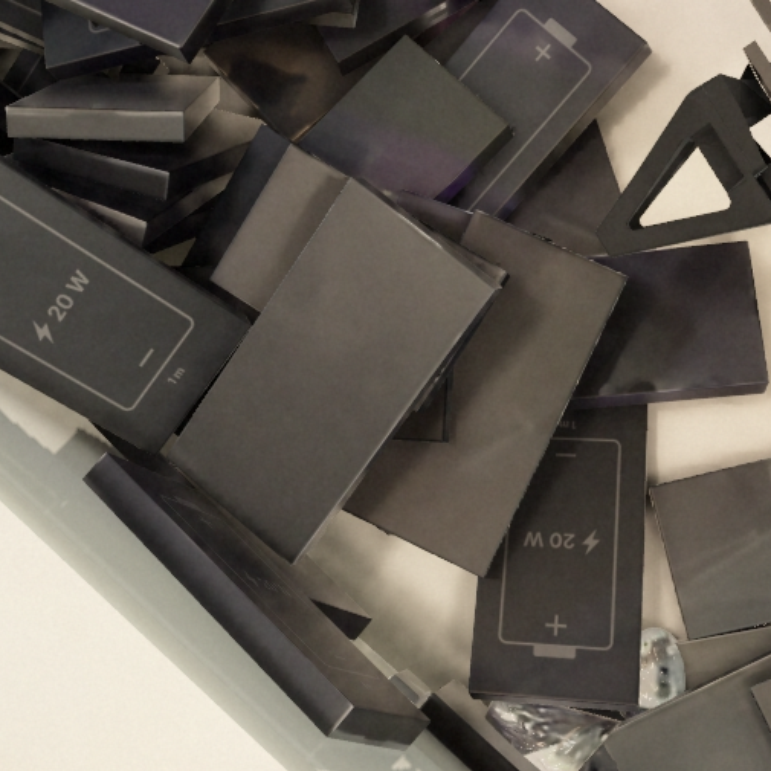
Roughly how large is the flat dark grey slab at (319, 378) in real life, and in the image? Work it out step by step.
Actual size ≈ 19.0 cm
Edges: (224, 508), (428, 230)
Size in the image = √((428 - 224)² + (508 - 230)²) = 345 px
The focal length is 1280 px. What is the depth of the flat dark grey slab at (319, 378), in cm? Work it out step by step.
Distance = focal length × actual size / size in the image = 1280 × 19.0 / 345 = 70.5 cm
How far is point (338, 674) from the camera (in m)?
0.580
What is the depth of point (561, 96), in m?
0.771
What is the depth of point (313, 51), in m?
0.820
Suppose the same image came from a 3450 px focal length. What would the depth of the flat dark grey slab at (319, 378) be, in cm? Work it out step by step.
Distance = focal length × actual size / size in the image = 3450 × 19.0 / 345 = 190.0 cm
